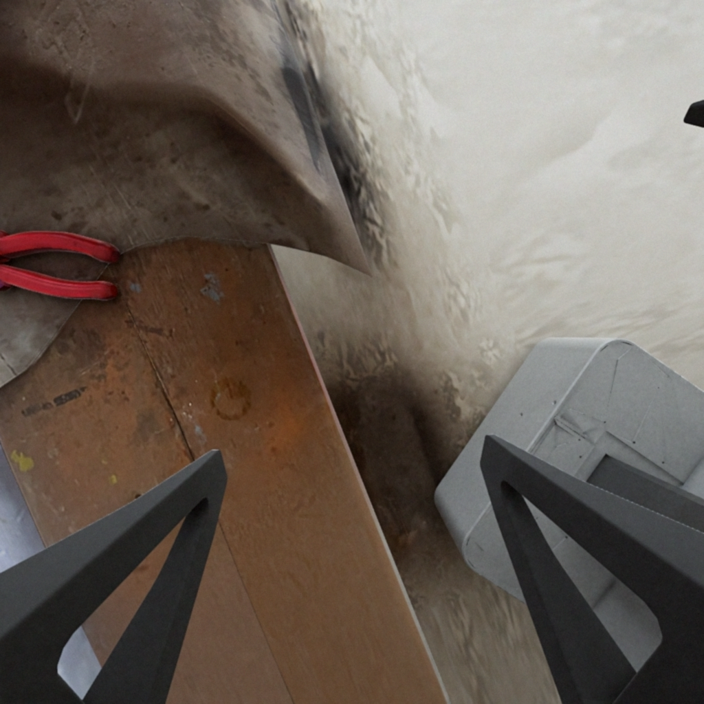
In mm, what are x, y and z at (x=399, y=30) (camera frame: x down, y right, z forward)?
(-767, 112, 763)

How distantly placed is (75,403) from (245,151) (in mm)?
310

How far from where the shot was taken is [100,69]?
1.019ft

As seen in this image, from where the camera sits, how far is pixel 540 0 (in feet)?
2.508

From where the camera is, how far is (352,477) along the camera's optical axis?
13.29 inches

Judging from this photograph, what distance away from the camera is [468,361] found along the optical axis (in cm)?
80.5

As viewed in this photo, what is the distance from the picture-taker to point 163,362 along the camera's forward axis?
327 mm

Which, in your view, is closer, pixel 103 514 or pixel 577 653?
pixel 577 653

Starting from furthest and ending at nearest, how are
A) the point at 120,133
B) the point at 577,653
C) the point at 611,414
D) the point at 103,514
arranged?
the point at 611,414
the point at 103,514
the point at 120,133
the point at 577,653

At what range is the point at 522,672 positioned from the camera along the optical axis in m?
0.848

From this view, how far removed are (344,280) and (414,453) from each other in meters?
0.472

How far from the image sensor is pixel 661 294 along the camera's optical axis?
2.636 feet

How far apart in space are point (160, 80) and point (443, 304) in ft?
2.146

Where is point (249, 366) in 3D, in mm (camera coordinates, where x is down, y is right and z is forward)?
(14, -105, 328)

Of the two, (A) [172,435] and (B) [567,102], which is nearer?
(A) [172,435]

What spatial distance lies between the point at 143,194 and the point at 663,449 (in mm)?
874

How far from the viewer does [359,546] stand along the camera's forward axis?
1.114ft

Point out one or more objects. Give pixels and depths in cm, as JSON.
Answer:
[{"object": "red pliers", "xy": [29, 278], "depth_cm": 30.0}]
